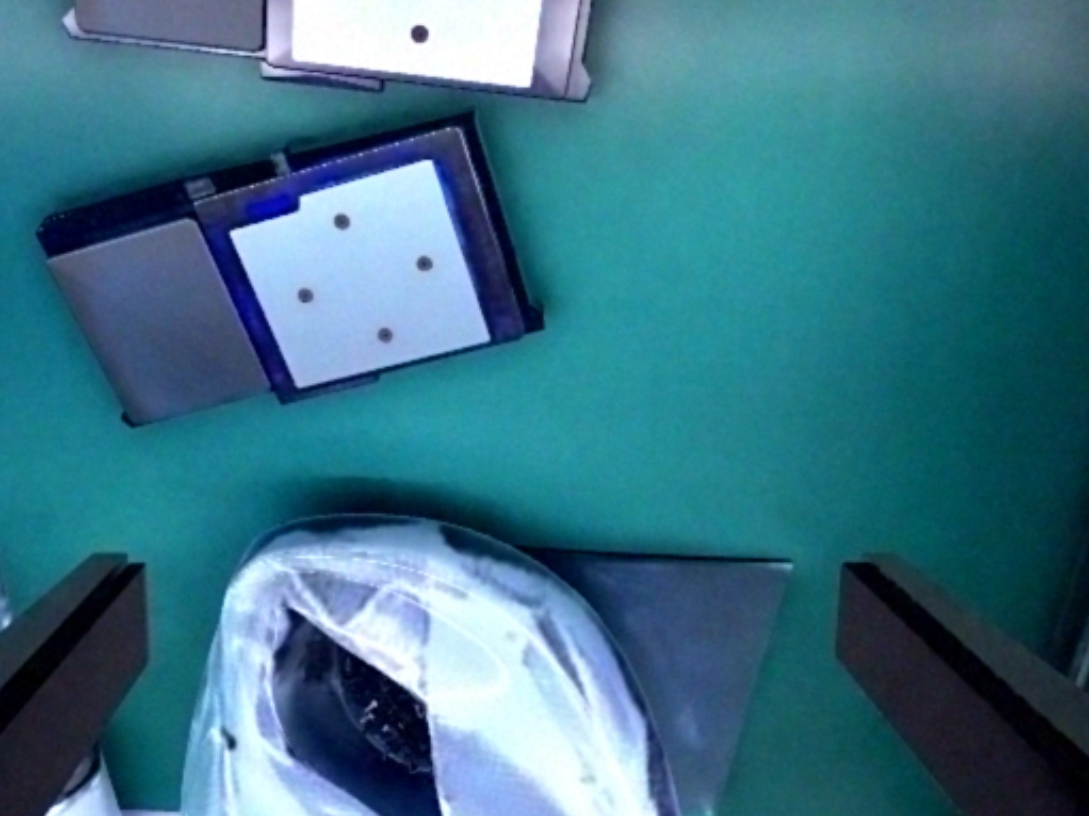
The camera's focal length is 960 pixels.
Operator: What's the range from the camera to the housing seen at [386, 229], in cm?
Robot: 23.8 cm
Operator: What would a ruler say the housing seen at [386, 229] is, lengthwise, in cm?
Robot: 11.8 cm
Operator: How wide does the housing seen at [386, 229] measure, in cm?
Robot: 6.8 cm
